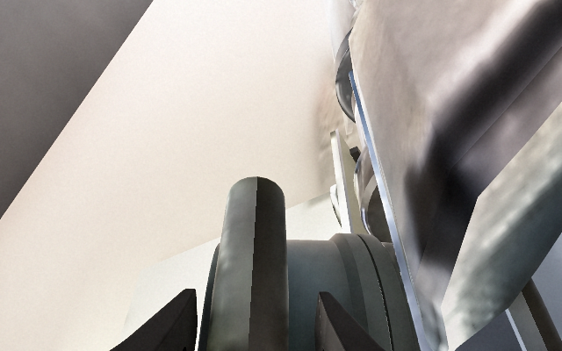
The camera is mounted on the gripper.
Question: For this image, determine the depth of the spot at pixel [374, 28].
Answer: 14.2 cm

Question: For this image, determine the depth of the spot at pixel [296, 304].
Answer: 12.4 cm

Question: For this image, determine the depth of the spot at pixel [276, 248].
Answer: 11.9 cm

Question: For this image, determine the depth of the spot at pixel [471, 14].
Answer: 9.7 cm

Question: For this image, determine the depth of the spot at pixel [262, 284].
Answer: 10.8 cm

